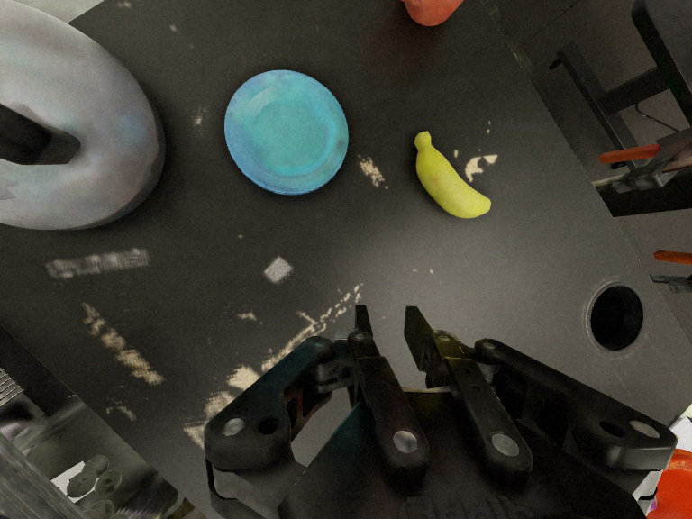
Out of pixel (621,153) and the yellow banana toy at (432,168), closest to the camera is the yellow banana toy at (432,168).
The real-world distance between the blue plate at (304,122) and the yellow banana toy at (432,168) is approximately 11.5cm.
The blue plate at (304,122) is at a depth of 22.0cm.
Taking depth into account, pixel (478,217) and pixel (416,36) are 17.9cm apart.
The estimated depth of pixel (416,36) from the camera is 24.3cm.
The estimated distance from pixel (102,321) to pixel (307,376) is 19.6cm.
